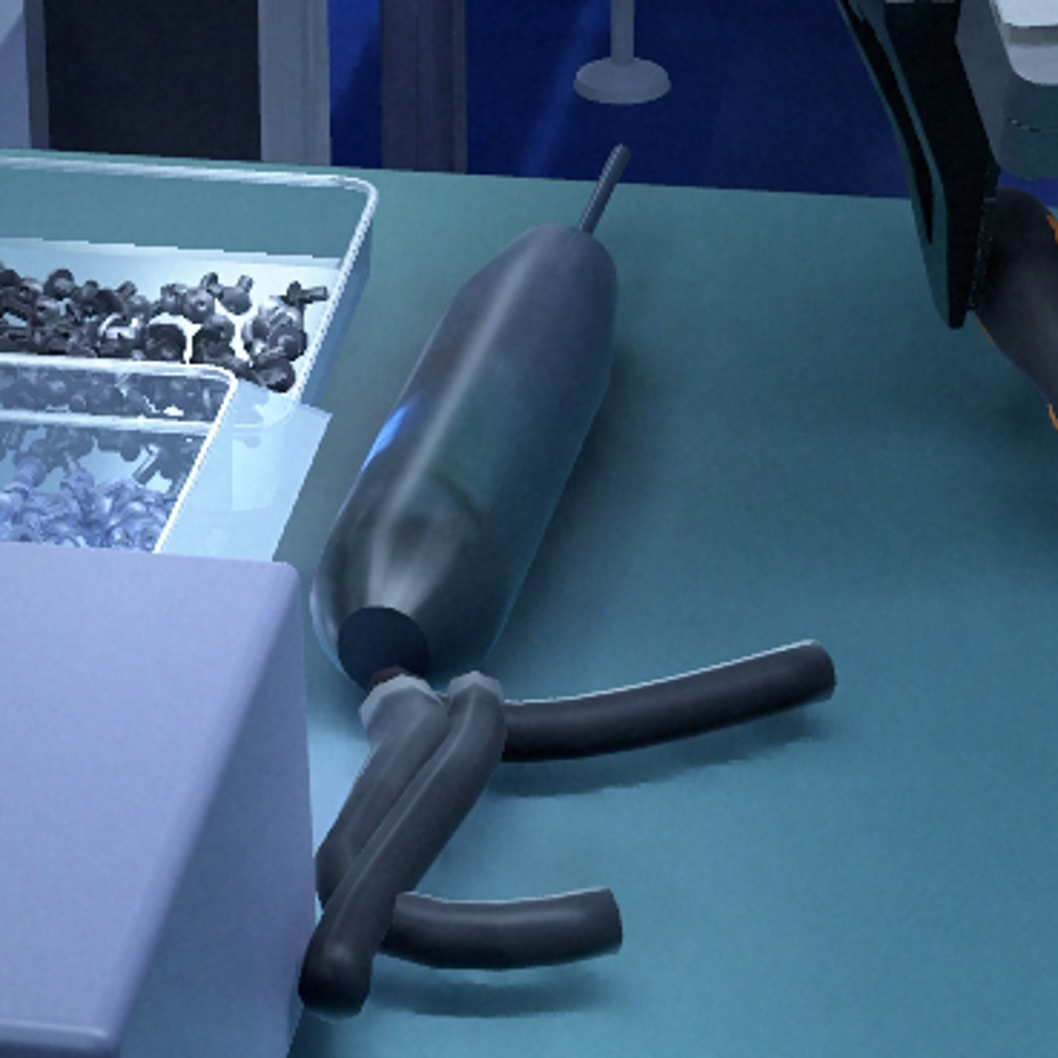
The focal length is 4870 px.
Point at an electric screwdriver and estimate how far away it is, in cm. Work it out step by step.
Location: (549, 354)
Endpoints: (407, 379), (578, 454)
Apparent size = √((578 − 407)² + (454 − 379)²) = 187 px
True size ≈ 3.5 cm
Depth = focal length × true size / apparent size = 4870 × 3.5 / 187 = 91.1 cm
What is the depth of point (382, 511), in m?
0.84
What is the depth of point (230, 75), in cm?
126.9
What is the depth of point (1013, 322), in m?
0.91
